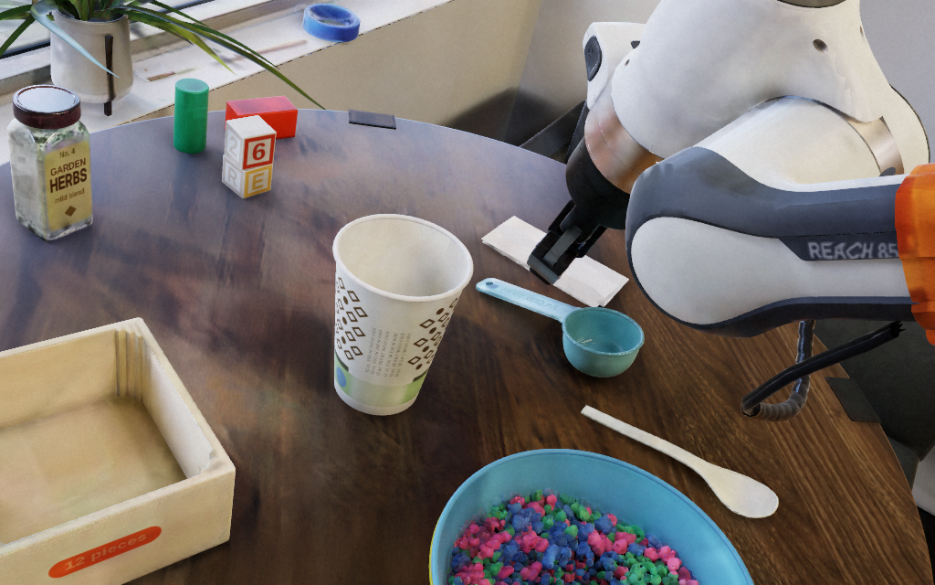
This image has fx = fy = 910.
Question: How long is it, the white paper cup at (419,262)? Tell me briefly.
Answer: About 13.1 cm.

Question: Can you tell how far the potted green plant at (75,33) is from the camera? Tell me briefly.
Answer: Somewhere near 111.1 cm.

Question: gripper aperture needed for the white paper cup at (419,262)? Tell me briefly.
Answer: About 7.4 cm.

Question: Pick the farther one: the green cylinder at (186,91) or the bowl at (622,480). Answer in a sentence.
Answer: The green cylinder is further away.

